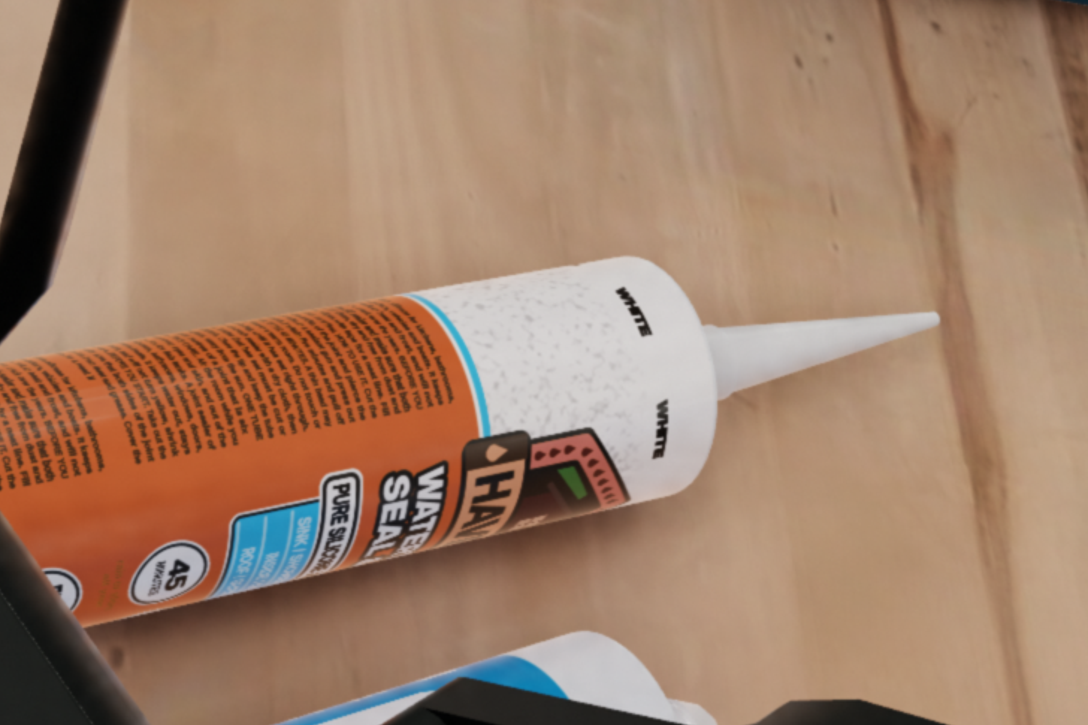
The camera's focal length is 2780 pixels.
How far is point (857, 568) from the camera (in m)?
0.574
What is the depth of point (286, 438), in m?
0.482
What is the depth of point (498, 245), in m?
0.586
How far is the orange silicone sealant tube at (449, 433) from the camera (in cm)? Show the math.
Actual size ≈ 4.7 cm
Opposite edges: (425, 290), (468, 540)
Size in the image = √((468 − 425)² + (540 − 290)²) = 254 px
Distance = focal length × actual size ÷ size in the image = 2780 × 4.7 ÷ 254 = 51.4 cm
